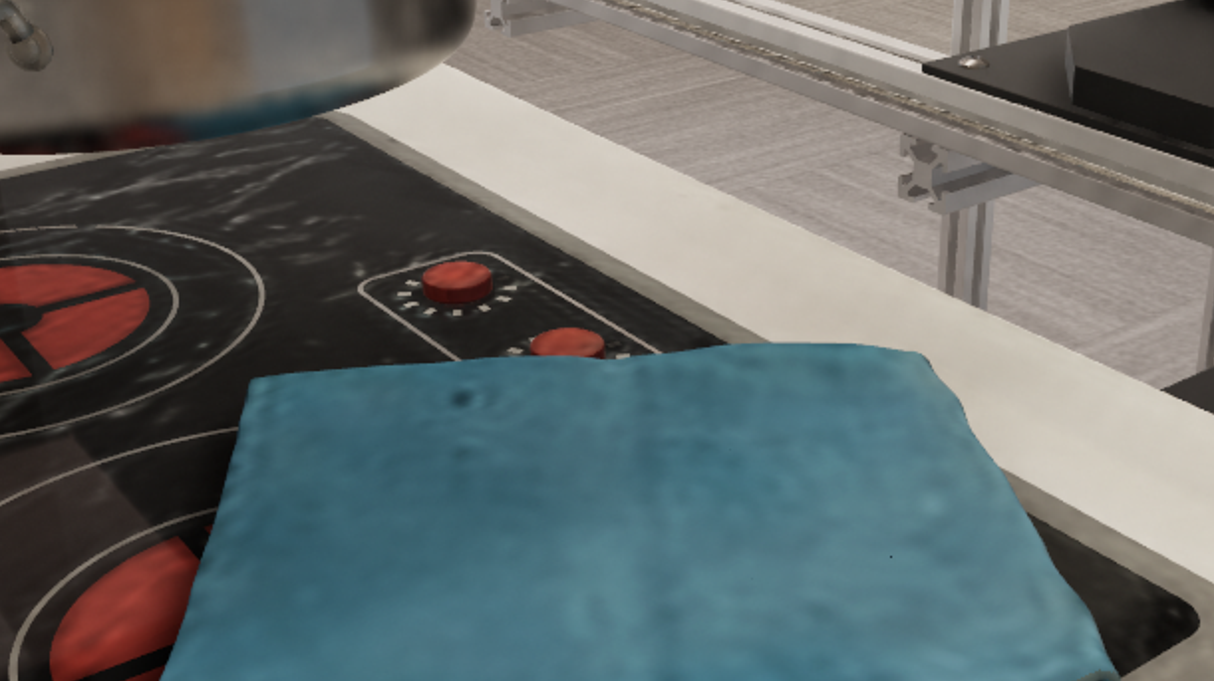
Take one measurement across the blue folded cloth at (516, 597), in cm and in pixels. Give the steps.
Physical size ≈ 10.6 cm
Edges: (183, 621), (1050, 561)
Apparent size = √((1050 − 183)² + (621 − 561)²) = 869 px
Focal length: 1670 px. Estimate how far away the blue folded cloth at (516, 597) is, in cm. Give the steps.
Depth = focal length × physical size ÷ apparent size = 1670 × 10.6 ÷ 869 = 20.4 cm
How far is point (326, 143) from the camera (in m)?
0.385
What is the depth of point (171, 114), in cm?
21.2
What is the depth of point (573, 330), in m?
0.288
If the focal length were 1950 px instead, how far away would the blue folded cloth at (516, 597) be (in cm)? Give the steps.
Depth = focal length × physical size ÷ apparent size = 1950 × 10.6 ÷ 869 = 23.8 cm
